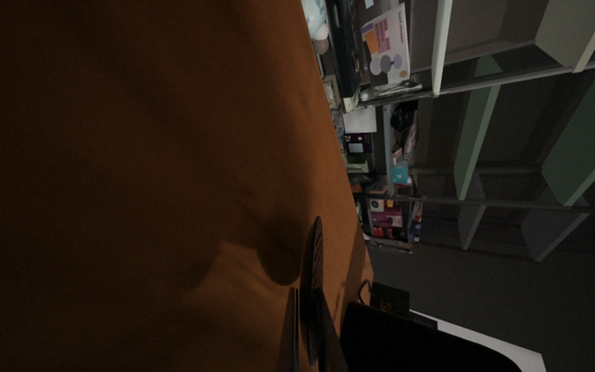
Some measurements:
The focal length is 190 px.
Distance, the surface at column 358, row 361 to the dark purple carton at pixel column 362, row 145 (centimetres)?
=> It's about 137.4 centimetres.
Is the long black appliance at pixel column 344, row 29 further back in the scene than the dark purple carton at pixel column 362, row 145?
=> no
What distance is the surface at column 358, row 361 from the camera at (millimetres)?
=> It's about 354 millimetres away.
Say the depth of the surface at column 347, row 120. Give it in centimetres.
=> Estimated at 137.7 centimetres.
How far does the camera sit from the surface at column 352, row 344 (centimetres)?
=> Roughly 37.4 centimetres from the viewpoint.
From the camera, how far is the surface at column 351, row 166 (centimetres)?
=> It's 202.1 centimetres away.
